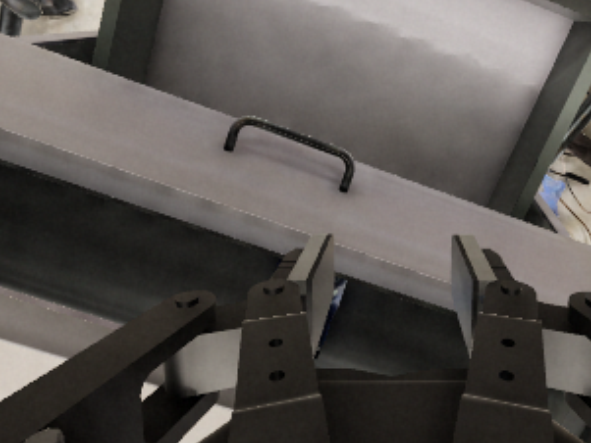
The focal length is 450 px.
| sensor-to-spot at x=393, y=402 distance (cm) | 7.9 |
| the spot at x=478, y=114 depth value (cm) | 55.0 |
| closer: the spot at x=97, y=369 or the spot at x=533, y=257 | spot at x=97, y=369 |
